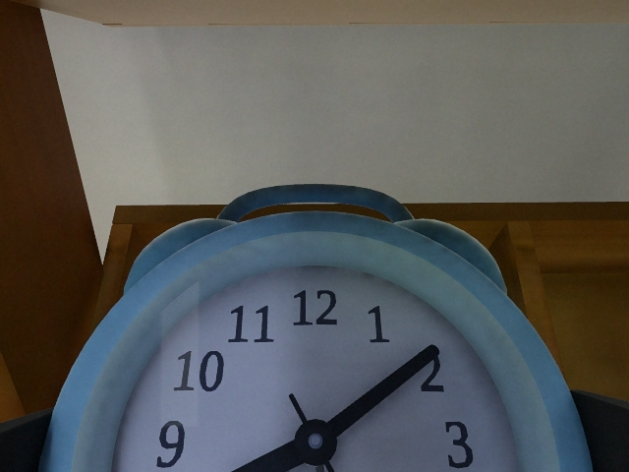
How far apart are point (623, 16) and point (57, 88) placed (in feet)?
0.512

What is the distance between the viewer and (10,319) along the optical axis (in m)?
0.103

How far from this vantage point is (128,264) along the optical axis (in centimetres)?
15.2

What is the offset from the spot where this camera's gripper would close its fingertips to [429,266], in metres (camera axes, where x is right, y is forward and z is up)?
(0.021, 0.006, 0.029)

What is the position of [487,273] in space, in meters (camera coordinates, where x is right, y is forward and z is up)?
(0.035, 0.096, -0.008)

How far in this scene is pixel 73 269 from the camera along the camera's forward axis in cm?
13.0

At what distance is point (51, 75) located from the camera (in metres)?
0.119

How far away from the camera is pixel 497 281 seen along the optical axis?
98 millimetres

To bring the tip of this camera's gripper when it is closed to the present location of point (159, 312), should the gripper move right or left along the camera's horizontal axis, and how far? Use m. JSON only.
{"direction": "left", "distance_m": 0.028}

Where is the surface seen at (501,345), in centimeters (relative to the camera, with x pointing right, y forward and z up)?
(3.2, 8.2, -1.9)

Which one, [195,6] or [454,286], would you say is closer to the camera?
[454,286]

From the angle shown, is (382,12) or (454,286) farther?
(382,12)

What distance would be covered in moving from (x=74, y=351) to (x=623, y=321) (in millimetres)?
193

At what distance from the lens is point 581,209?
0.510ft

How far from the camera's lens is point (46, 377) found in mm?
117

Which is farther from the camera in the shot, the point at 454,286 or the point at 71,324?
the point at 71,324

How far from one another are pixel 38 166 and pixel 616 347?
20.0cm

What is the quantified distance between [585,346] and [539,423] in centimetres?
12.3

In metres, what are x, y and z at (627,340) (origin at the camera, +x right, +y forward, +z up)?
(0.119, 0.179, -0.040)

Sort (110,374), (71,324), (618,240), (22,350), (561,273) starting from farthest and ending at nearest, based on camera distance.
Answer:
(561,273)
(618,240)
(71,324)
(22,350)
(110,374)

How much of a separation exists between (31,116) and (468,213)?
4.99 inches

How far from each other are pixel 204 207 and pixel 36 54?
6.4 centimetres

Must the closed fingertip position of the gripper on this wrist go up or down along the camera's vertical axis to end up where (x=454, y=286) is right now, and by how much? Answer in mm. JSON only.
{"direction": "up", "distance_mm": 25}

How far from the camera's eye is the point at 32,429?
7.0cm

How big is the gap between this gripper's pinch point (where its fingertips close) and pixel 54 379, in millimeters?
76

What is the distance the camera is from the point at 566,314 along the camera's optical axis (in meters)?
0.184

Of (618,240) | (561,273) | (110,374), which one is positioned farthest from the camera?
(561,273)
